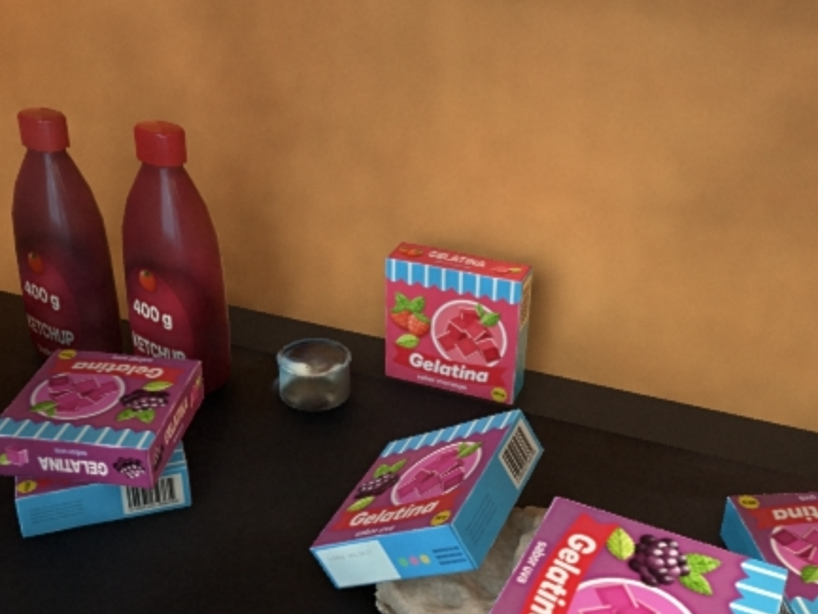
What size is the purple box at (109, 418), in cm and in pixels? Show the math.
Physical size ~ 9.6 cm
Opposite edges: (5, 409), (186, 425)
Size in pixels = sqrt((186 - 5)**2 + (425 - 409)**2) = 182 px
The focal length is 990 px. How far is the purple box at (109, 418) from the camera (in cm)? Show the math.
Depth = focal length * physical size / size in pixels = 990 * 9.6 / 182 = 52.2 cm
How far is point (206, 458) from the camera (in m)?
0.58
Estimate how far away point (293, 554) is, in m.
0.51
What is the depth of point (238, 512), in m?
0.54
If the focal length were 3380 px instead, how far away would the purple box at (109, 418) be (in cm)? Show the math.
Depth = focal length * physical size / size in pixels = 3380 * 9.6 / 182 = 178.3 cm
